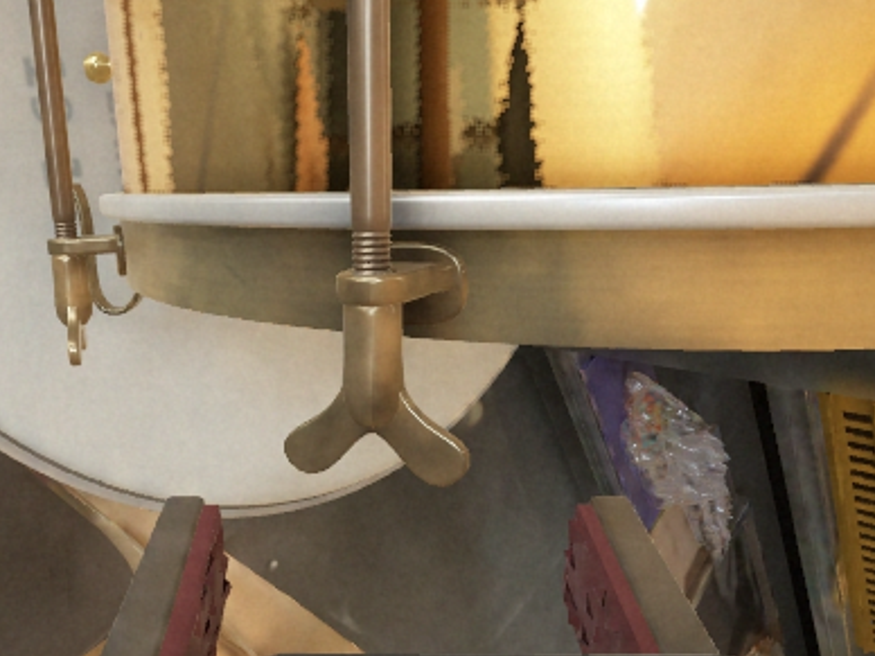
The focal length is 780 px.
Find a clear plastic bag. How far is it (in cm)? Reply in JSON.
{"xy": [648, 424], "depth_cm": 120.9}
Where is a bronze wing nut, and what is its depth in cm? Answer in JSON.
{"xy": [395, 413], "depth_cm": 12.8}
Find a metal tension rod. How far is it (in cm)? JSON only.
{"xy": [64, 208], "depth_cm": 22.0}
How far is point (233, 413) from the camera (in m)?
0.384
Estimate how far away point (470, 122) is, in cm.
13.2
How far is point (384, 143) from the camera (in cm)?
12.0
